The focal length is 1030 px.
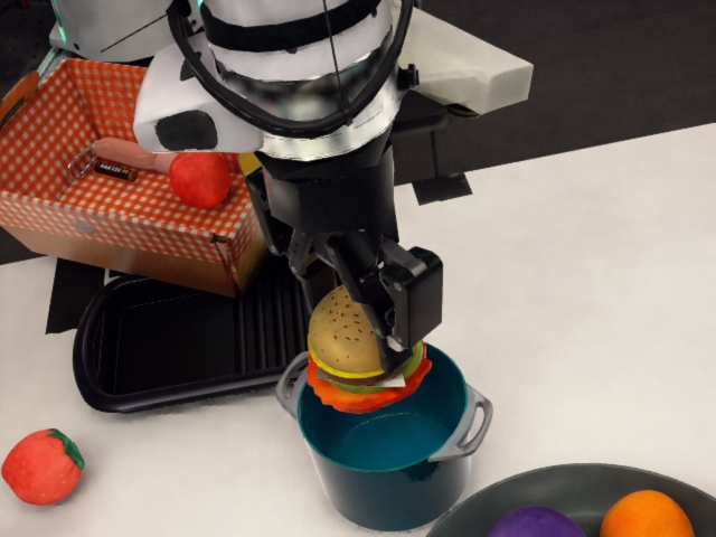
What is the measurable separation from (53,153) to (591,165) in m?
0.495

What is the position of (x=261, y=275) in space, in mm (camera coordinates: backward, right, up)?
(-893, -84, -6)

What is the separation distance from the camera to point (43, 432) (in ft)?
2.483

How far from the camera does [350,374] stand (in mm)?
624

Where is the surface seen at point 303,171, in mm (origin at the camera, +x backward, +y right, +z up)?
(-506, -27, 48)

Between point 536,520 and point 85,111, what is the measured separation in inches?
23.30

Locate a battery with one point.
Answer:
(101, 167)

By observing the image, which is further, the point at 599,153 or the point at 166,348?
the point at 599,153

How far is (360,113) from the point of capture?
48.2 centimetres

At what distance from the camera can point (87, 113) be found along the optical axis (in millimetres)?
977

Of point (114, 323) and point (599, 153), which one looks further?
point (599, 153)

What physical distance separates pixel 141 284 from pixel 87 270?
8.9 cm

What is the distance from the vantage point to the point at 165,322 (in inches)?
34.59

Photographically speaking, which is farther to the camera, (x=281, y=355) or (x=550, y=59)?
(x=550, y=59)

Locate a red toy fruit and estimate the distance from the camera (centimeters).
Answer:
(31, 474), 73.2 centimeters

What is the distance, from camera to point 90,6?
1017mm

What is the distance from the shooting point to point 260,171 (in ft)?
1.995

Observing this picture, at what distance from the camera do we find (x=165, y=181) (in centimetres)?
95.2

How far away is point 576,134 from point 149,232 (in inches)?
62.55
